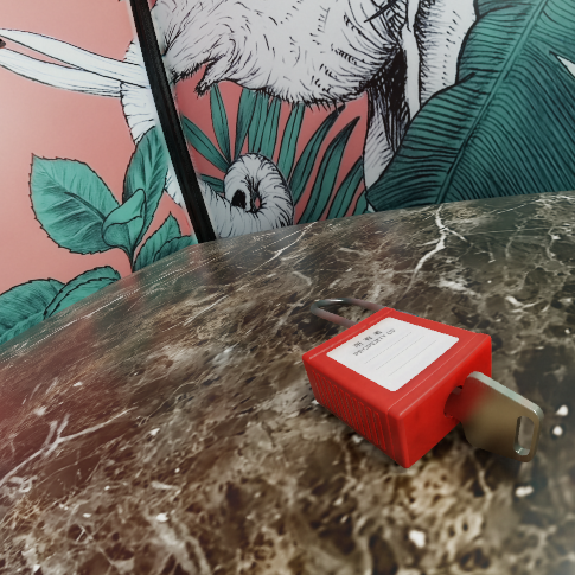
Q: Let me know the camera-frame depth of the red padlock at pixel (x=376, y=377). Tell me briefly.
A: Roughly 81 mm.
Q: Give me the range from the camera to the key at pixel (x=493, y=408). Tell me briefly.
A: 61 mm from the camera.
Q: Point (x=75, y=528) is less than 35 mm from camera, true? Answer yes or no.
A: no
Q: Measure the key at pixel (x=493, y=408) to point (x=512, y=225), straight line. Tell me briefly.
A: Close to 210 mm.
